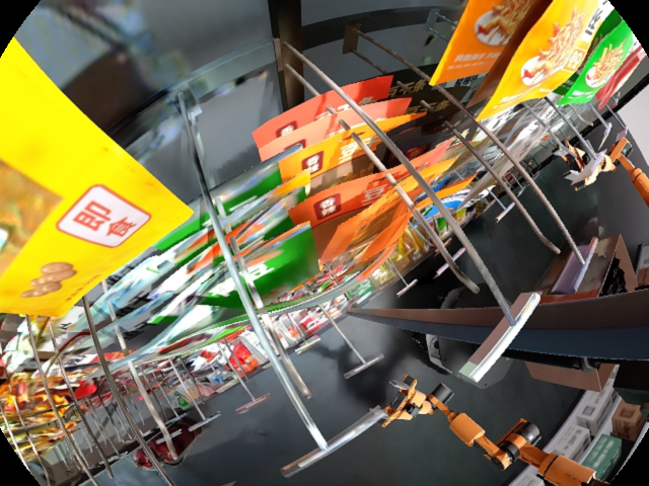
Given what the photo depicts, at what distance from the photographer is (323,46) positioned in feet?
0.941

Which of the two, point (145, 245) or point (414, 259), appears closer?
point (145, 245)

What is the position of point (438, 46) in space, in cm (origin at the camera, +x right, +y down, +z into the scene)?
(24.3, -42.0, 39.7)

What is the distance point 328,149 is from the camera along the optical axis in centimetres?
23.4

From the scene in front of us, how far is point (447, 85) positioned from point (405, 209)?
0.200 m

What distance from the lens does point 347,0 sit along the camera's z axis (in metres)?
0.224

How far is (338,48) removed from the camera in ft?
0.992

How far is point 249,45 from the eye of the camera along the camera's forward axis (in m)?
0.224

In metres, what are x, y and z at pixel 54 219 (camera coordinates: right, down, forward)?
(-0.132, -0.012, 0.075)

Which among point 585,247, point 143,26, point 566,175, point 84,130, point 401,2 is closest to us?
point 84,130

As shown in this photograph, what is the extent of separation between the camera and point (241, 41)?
0.710ft

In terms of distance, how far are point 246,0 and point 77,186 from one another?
244 millimetres

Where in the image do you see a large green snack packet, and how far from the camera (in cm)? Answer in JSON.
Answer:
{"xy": [574, 97], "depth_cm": 19.6}

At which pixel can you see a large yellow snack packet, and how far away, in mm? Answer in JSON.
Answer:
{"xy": [541, 58], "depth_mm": 110}

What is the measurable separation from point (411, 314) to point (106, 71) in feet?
1.878

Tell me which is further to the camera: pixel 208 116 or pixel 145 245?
pixel 208 116

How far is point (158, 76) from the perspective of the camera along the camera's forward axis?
19.2 centimetres

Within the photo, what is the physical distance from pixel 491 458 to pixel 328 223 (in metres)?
0.707

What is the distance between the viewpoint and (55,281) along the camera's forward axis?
10.4 centimetres
